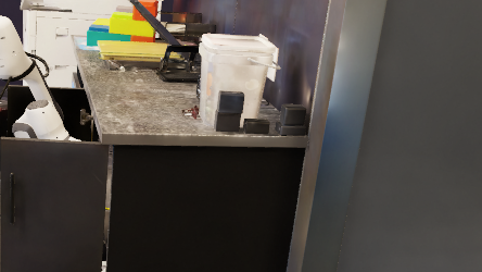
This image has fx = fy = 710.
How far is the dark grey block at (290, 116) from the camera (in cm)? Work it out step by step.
Physical span ~ 9.3 cm
Endpoints: (290, 104), (290, 136)
Apparent span = 136 - 104 = 32 px
Depth = focal length * physical span / apparent span = 710 * 9.3 / 32 = 206.3 cm
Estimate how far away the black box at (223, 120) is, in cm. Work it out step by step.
Physical span ~ 7.7 cm
Endpoints: (213, 119), (239, 123)
Apparent span = sqrt((239 - 213)**2 + (123 - 119)**2) = 26 px
Depth = focal length * physical span / apparent span = 710 * 7.7 / 26 = 210.3 cm
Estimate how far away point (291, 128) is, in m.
2.103
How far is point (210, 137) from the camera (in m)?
2.068
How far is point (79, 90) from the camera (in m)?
2.580
